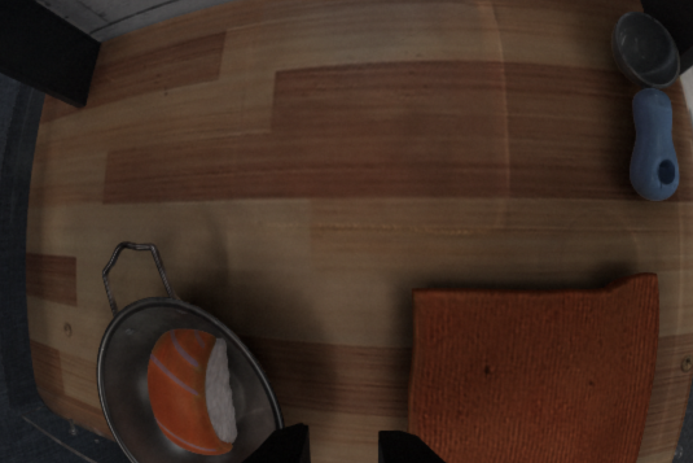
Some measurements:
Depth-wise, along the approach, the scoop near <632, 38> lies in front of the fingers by 13 millimetres.
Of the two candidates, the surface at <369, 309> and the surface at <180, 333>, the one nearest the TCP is the surface at <369, 309>.
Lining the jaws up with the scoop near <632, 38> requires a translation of 131 millimetres right and 162 millimetres up.
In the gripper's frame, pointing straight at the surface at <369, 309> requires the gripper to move up.
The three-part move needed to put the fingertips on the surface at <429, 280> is 31 millimetres right, 54 millimetres up and 35 millimetres forward.
